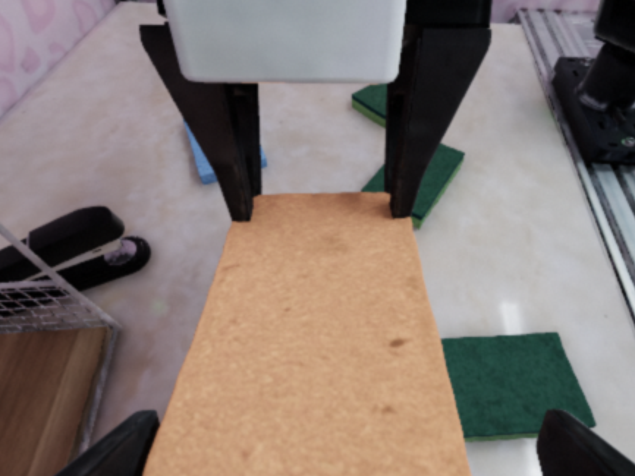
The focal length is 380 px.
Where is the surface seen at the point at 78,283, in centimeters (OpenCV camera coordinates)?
(-20.8, 4.0, 35.3)

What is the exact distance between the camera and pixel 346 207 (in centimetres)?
14.9

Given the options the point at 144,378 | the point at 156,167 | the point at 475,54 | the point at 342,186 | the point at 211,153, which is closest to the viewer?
the point at 475,54

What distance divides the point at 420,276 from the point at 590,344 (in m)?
0.280

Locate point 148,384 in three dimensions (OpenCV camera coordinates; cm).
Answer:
(-12.8, 11.2, 30.5)

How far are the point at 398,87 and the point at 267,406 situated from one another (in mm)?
110

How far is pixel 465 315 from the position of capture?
0.325 m

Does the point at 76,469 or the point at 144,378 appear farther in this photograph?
the point at 144,378

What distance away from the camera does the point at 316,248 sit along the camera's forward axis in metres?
0.131

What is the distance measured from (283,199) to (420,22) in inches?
3.12

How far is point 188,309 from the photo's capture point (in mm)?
341

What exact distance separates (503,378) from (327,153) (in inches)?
11.81

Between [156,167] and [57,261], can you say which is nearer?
[57,261]

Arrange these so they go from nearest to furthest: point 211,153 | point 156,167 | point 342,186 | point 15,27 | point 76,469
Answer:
point 76,469
point 211,153
point 342,186
point 156,167
point 15,27

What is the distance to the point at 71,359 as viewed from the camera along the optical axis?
304mm

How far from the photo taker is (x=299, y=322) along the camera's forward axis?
10.7 centimetres

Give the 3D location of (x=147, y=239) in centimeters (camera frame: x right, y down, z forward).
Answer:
(-16.5, 0.1, 38.9)

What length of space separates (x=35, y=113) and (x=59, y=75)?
9.0 cm

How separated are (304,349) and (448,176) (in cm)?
34.1

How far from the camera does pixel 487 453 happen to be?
26.4 cm

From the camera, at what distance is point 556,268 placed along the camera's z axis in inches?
13.71

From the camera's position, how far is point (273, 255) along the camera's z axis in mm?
129

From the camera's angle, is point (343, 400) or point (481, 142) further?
point (481, 142)
